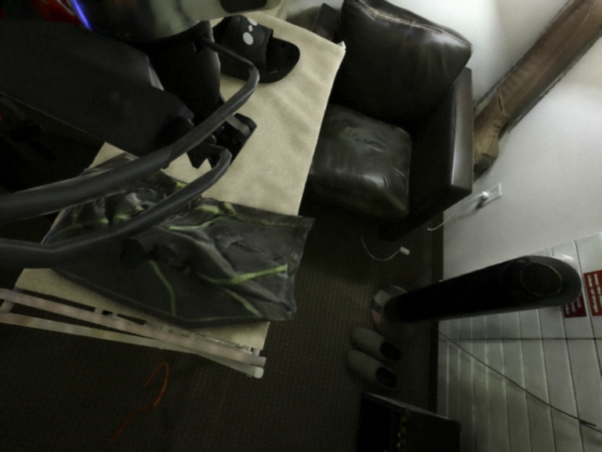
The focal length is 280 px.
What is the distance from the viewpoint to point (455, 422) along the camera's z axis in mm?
1015

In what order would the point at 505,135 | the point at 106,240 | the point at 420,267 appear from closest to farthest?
the point at 106,240
the point at 505,135
the point at 420,267

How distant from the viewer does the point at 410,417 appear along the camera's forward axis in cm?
99.2

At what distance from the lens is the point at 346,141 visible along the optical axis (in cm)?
139.1

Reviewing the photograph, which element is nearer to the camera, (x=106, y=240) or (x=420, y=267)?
(x=106, y=240)

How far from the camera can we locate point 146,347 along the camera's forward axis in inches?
49.04

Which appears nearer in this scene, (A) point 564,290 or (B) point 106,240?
(B) point 106,240

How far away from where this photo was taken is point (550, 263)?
759 millimetres

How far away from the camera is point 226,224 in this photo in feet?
1.475

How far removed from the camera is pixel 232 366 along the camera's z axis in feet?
1.360

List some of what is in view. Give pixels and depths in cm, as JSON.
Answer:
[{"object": "folding stand", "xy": [210, 351], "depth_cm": 39.5}, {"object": "tower fan", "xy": [537, 273], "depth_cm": 74.9}, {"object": "slipper", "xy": [363, 340], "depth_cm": 139.6}]

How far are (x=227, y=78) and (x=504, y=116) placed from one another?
139.6cm

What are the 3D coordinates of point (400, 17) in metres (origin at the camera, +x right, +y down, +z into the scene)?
(0.434, -0.912, 1.227)

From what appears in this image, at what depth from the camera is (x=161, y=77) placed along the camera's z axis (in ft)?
0.646

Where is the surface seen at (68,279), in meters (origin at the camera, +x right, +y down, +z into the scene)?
(-0.321, 0.074, 0.386)

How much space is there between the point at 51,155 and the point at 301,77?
73.4 cm

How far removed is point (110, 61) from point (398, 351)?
1597mm

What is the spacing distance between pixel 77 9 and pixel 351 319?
4.966 ft
